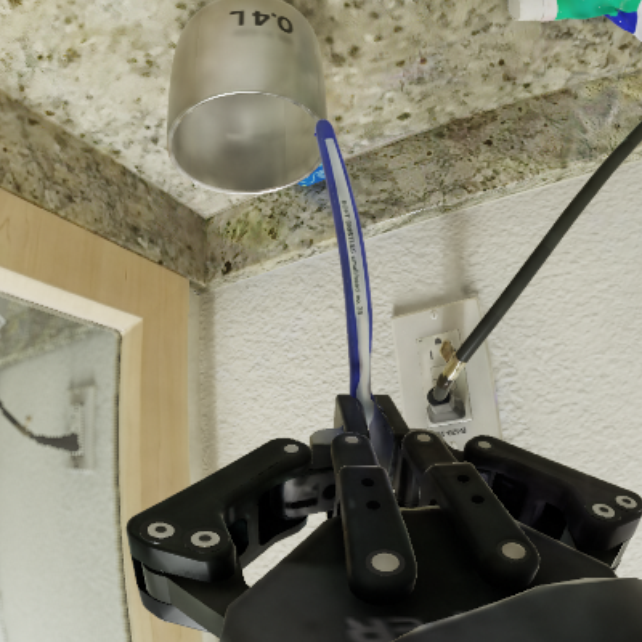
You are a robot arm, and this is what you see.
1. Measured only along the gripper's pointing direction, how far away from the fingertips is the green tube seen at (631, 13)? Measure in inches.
Approx. 2.5 in.
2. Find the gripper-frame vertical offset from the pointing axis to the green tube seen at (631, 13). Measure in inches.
9.4 in up.
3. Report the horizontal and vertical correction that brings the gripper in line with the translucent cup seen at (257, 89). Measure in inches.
1.6 in to the left / 5.3 in up.
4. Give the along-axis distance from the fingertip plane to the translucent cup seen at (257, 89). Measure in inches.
Approx. 1.1 in.
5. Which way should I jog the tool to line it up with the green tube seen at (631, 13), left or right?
Right.
